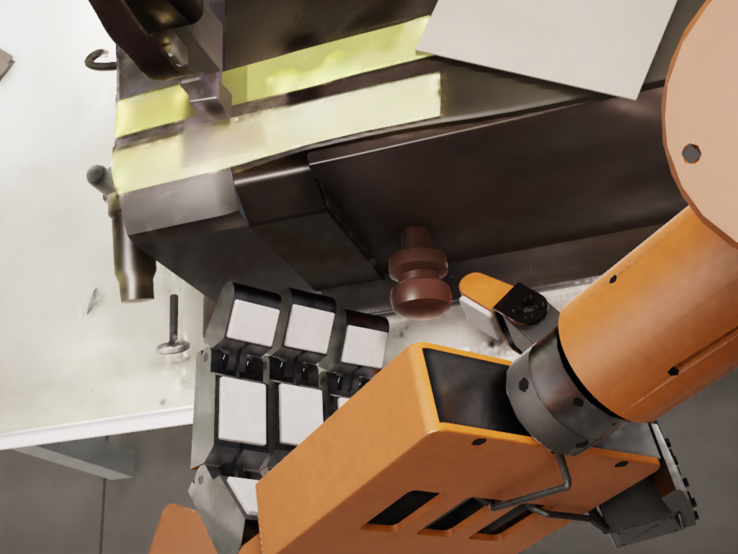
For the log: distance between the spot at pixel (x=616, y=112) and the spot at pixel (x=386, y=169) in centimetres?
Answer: 11.4 cm
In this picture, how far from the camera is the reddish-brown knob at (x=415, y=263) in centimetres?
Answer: 51.7 cm
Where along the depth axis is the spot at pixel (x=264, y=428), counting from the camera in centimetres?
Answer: 48.6 cm
